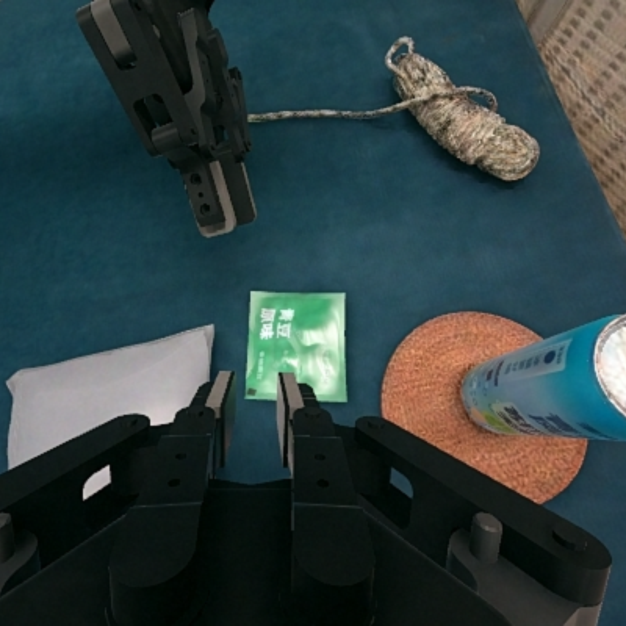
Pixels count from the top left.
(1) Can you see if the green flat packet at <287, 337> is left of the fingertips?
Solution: No.
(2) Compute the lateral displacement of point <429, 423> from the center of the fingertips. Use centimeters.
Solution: right 13.6
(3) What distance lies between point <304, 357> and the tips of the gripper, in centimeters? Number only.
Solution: 16.5
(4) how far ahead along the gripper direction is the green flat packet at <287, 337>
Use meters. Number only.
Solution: 0.169
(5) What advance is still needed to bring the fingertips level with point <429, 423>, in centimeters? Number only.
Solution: 12.1
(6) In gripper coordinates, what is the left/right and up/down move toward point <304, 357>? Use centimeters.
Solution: right 3.8, then down 3.3
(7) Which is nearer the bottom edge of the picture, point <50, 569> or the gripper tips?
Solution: Point <50, 569>.
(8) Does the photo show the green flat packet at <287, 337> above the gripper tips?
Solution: Yes.
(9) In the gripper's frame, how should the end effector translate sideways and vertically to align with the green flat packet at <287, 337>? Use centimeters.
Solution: right 2.4, then down 1.8
